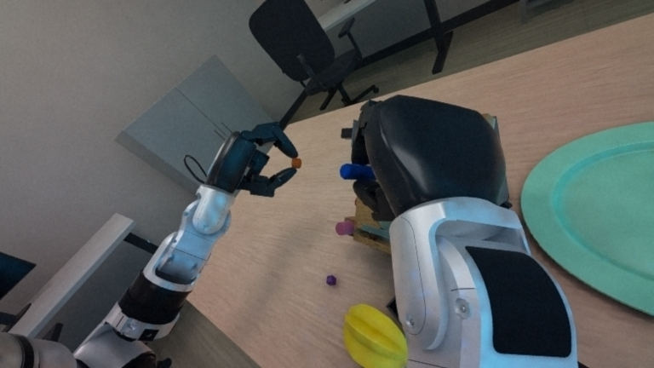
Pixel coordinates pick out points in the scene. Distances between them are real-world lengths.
1. Checking: how far is the spot at pixel <226, 345> from the spot at pixel <252, 163>?
143.2 cm
2. What is the distance between the camera and the spot at pixel <252, 163>?
38.2 cm
3. How far is the spot at pixel <460, 134> from me, looking through this camera?
14.2 cm
4. Which is at a greater distance from the camera, the spot at pixel <226, 345> or the spot at pixel <268, 141>?
the spot at pixel <226, 345>
5. Give me the depth of the spot at pixel <380, 130>.
14.3 cm
6. Which is the far one, the spot at pixel <59, 344> or the spot at pixel <247, 182>?
the spot at pixel <247, 182>
